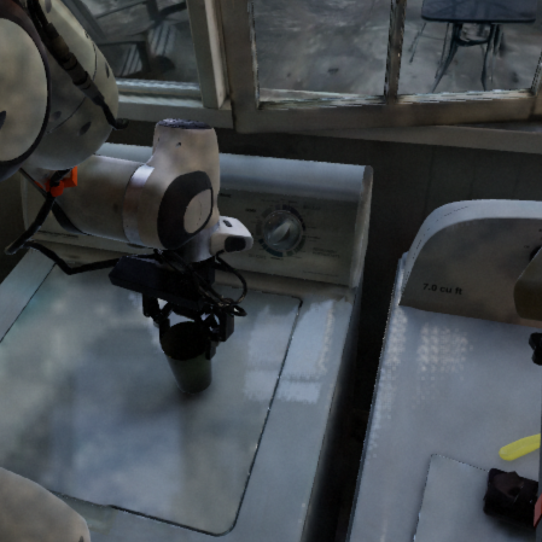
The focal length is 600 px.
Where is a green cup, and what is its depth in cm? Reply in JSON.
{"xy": [174, 345], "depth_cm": 93.5}
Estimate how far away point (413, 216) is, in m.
1.30
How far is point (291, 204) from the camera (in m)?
1.04
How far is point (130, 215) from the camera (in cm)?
65.9
